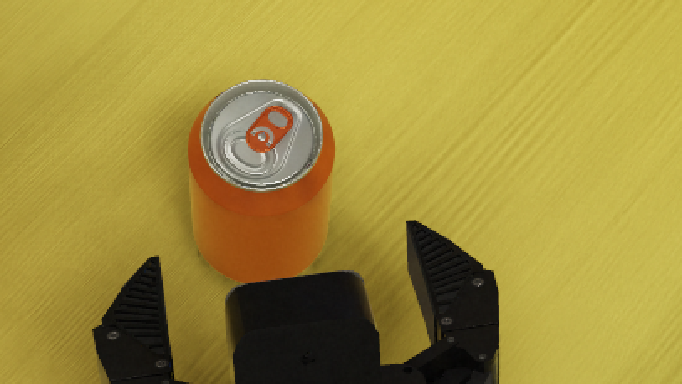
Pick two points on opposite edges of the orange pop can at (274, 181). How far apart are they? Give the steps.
True size: about 6.4 cm
Opposite edges: (189, 181), (333, 181)
Size in pixels = 333 - 189 = 144 px
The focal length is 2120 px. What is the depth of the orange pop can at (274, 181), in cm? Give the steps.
Depth = focal length * true size / size in pixels = 2120 * 6.4 / 144 = 94.2 cm
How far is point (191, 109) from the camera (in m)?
1.071
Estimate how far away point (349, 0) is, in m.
1.109
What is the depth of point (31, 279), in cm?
102.1
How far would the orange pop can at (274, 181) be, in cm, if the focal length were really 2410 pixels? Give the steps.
Depth = focal length * true size / size in pixels = 2410 * 6.4 / 144 = 107.1 cm
